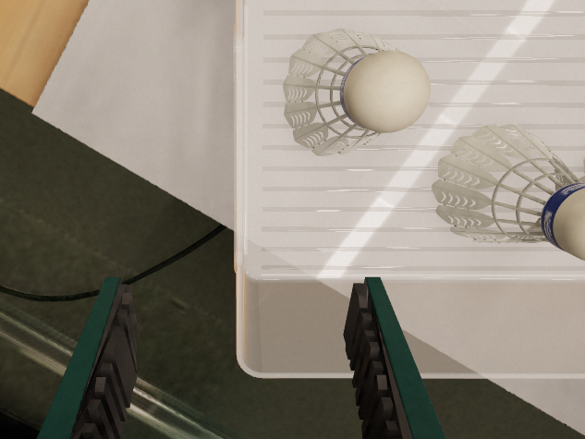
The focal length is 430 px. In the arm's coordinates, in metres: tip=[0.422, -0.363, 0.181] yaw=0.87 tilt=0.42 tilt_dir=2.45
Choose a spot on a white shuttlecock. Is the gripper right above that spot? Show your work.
White shuttlecock: pixel (560, 228)
Where the gripper would land: (245, 214)
Offset right in the image ≈ 0.109 m
Offset up in the image ≈ 0.013 m (as if seen from straight overhead; perspective puts the point's pixel below the landing spot)
Image right, in the arm's axes = (cos(yaw), sin(yaw)) = (cos(0.87), sin(0.87)) = (0.645, 0.764)
Image up, in the arm's axes = (-sin(yaw), cos(yaw)) = (-0.764, 0.645)
Move = offset right × image right + offset up × image up = 0.109 × (0.645, 0.764) + 0.013 × (-0.764, 0.645) = (0.060, 0.092) m
New position = tip + move = (0.422, -0.363) + (0.060, 0.092) = (0.482, -0.271) m
Length of the move = √(0.060² + 0.092²) = 0.110 m
Lined up (within 0.02 m)? 0.110 ≥ 0.02, so no
